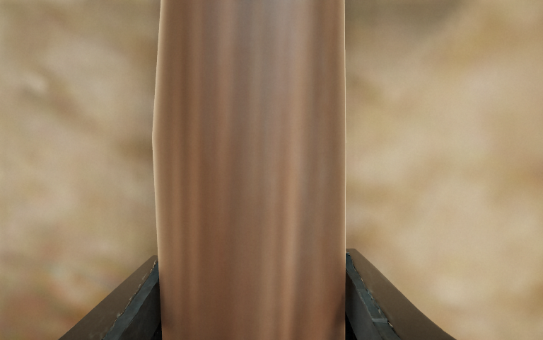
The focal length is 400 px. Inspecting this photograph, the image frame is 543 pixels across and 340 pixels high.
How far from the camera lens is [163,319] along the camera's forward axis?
79mm

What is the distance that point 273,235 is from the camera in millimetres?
67

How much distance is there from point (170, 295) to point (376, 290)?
3.9 cm

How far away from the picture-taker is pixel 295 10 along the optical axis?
2.52 inches

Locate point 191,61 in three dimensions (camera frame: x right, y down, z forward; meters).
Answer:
(-0.013, -0.018, 0.065)

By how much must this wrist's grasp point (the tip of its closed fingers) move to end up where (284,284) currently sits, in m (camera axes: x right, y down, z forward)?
(0.006, -0.005, -0.029)

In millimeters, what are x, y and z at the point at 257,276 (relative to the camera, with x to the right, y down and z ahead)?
(-2, 18, 68)

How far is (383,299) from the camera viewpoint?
7.1 centimetres

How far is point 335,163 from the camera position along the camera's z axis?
7.2cm

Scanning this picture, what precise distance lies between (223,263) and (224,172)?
1.6 cm

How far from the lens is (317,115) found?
0.222 ft

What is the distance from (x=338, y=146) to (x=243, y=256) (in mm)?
26

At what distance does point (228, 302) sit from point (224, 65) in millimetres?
40

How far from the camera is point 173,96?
6.8 centimetres

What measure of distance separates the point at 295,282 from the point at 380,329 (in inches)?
0.62

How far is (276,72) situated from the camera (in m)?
0.064

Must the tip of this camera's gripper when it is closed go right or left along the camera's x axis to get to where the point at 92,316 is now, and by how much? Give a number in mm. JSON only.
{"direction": "left", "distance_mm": 26}

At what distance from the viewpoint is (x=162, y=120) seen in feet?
0.231

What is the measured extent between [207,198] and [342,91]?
0.031 metres

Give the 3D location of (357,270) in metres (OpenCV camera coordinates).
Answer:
(0.018, 0.021, 0.084)

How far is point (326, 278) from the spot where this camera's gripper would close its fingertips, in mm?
29
